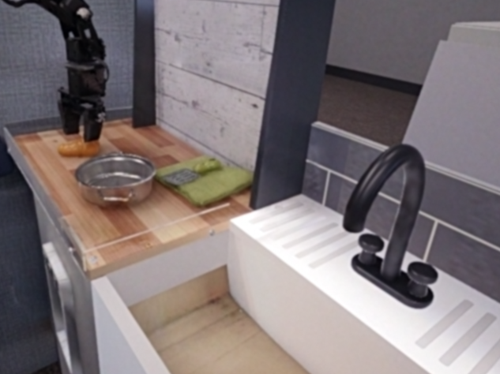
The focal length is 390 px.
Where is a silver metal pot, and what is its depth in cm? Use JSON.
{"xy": [118, 182], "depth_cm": 51.7}
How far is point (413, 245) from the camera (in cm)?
40.0
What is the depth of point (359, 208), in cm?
27.3
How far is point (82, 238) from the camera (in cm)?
40.4
